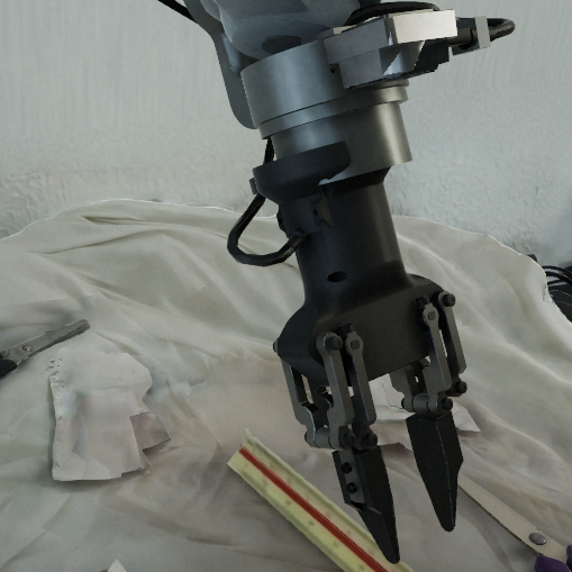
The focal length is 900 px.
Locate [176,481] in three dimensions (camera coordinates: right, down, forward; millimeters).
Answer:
(-65, 117, 537)

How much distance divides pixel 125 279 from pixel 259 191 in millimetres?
270

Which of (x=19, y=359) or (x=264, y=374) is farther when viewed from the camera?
(x=264, y=374)

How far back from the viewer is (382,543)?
1.432 ft

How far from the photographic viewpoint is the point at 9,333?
2.007 feet

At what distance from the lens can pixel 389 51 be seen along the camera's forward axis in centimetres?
36.8

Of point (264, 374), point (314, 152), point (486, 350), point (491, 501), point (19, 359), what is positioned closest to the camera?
point (314, 152)

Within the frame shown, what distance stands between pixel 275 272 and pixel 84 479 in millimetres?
254

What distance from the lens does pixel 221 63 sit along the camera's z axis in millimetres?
460

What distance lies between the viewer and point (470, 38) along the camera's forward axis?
41.2cm

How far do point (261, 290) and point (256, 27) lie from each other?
0.32m

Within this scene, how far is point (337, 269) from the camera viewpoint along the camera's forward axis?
41.6 centimetres

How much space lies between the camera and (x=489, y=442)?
60.0cm

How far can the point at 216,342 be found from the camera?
0.64 m

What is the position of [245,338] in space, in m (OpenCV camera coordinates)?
(-0.030, 0.039, 0.662)

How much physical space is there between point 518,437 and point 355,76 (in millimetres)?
303

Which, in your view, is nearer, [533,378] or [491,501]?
[491,501]
